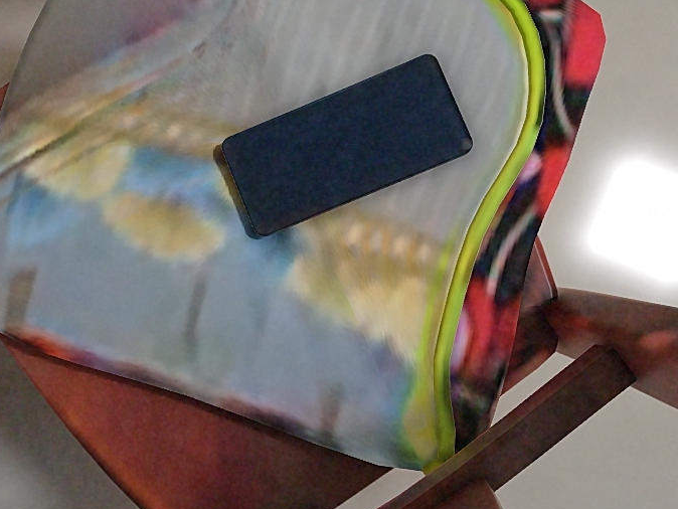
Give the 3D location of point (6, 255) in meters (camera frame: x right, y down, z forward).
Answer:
(-0.236, 0.000, 0.502)

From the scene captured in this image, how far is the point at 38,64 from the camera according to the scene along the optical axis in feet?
1.686

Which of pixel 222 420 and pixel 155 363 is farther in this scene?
pixel 222 420

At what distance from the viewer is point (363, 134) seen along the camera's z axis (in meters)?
0.479

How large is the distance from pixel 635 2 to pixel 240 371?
0.757 metres

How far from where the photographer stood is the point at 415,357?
0.475 metres

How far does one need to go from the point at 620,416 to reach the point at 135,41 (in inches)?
29.04

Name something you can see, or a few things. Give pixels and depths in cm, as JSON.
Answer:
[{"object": "black phone", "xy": [331, 150], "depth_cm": 47.9}]

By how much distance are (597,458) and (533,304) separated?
49.9cm

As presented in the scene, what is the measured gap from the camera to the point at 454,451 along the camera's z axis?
473 mm

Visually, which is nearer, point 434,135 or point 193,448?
point 434,135

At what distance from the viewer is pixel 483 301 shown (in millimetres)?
490

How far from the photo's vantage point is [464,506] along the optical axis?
38.6 centimetres

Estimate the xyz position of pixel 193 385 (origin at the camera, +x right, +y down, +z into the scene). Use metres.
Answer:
(-0.098, 0.089, 0.484)

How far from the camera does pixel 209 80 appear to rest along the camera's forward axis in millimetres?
500

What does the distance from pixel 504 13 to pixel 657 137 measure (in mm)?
532

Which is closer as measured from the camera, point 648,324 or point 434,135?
point 648,324

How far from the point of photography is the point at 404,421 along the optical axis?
47.2cm
